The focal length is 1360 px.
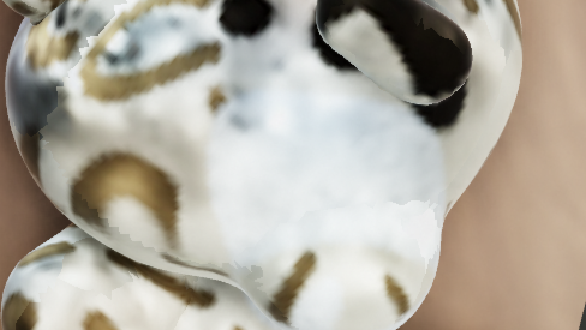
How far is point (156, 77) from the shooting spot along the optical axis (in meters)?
0.101

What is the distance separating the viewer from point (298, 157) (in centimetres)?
10.3

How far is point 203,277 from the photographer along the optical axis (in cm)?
12.1

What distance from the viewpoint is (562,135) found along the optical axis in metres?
0.138

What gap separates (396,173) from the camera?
10.5 cm

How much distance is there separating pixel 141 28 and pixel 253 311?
3.1cm

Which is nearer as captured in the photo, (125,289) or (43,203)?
(125,289)

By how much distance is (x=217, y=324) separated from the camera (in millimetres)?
119

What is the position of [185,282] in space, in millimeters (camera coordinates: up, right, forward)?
(-10, -9, 119)

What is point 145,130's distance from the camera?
10.2cm

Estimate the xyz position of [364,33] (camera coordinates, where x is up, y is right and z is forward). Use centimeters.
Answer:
(0.9, 0.5, 9.5)

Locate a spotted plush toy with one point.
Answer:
[180, 33]

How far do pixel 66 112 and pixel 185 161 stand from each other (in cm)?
1.1

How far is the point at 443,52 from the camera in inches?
3.86

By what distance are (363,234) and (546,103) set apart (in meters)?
0.039
